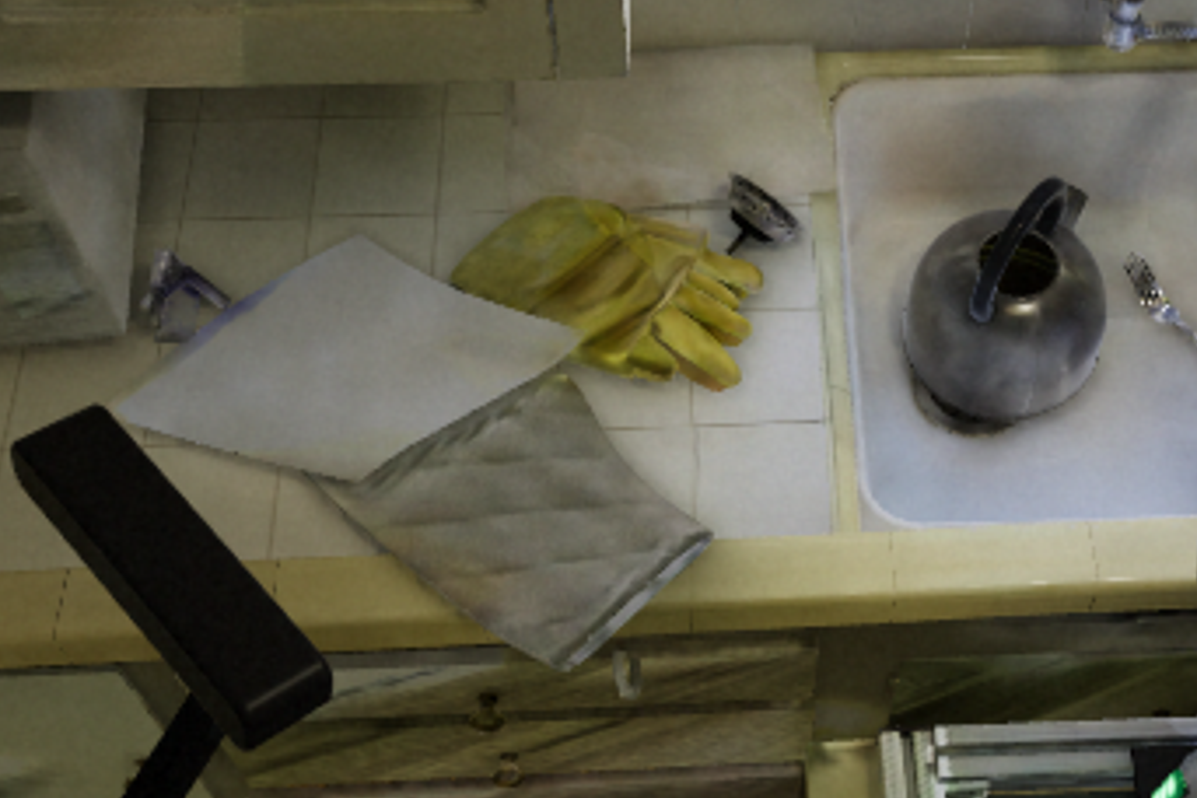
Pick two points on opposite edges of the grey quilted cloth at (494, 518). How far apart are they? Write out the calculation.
Real span ≈ 19.0 cm
Opposite edges: (427, 582), (597, 420)
Apparent span = √((597 − 427)² + (582 − 420)²) = 235 px
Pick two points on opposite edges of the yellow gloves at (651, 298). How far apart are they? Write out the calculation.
Real span ≈ 25.0 cm
Opposite edges: (466, 254), (752, 323)
Apparent span = √((752 − 466)² + (323 − 254)²) = 294 px
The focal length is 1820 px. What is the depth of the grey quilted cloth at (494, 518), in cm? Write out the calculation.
Distance from the camera = focal length × real span / apparent span = 1820 × 19.0 / 235 = 147.1 cm
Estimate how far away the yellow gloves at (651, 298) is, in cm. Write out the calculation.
Distance from the camera = focal length × real span / apparent span = 1820 × 25.0 / 294 = 154.8 cm
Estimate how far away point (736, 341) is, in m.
1.536
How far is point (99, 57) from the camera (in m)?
1.194
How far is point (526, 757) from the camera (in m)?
1.640
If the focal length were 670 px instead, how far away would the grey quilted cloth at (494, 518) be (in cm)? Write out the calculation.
Distance from the camera = focal length × real span / apparent span = 670 × 19.0 / 235 = 54.2 cm
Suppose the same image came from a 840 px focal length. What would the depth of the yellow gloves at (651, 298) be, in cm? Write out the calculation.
Distance from the camera = focal length × real span / apparent span = 840 × 25.0 / 294 = 71.4 cm
